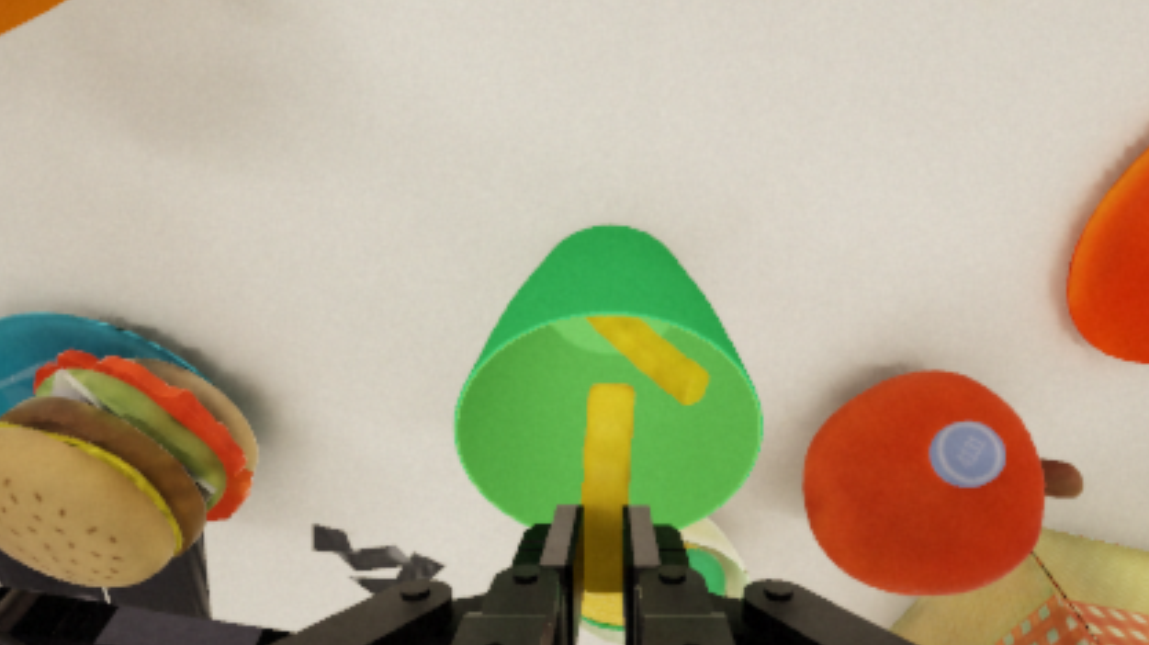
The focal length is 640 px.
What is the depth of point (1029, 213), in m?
0.207
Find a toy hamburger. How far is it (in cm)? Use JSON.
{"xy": [45, 464], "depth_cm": 18.8}
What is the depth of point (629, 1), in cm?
16.9
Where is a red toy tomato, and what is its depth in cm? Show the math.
Location: (918, 453)
Edges: (846, 573), (1008, 404)
Apparent span = √((1008 − 846)² + (573 − 404)²) = 234 px
Physical span ≈ 7.7 cm
Distance = focal length × physical span ÷ apparent span = 640 × 7.7 ÷ 234 = 21.1 cm
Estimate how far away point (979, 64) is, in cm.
17.9
